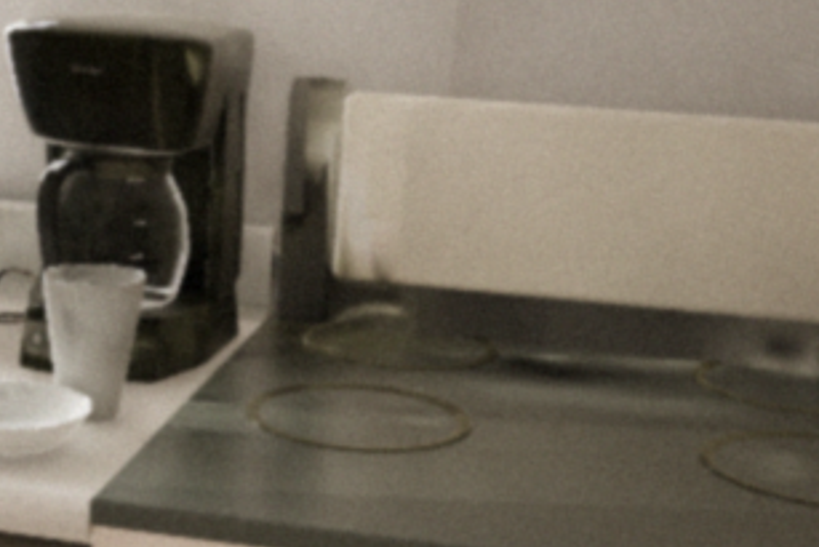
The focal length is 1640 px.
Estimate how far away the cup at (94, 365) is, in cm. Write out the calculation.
Real size: about 14.4 cm
Opposite edges: (94, 264), (94, 423)
Apparent size = 423 - 264 = 159 px
Depth = focal length * real size / apparent size = 1640 * 14.4 / 159 = 148.5 cm
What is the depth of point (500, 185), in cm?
165.7
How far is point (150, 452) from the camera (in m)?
1.330
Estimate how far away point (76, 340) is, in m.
1.389
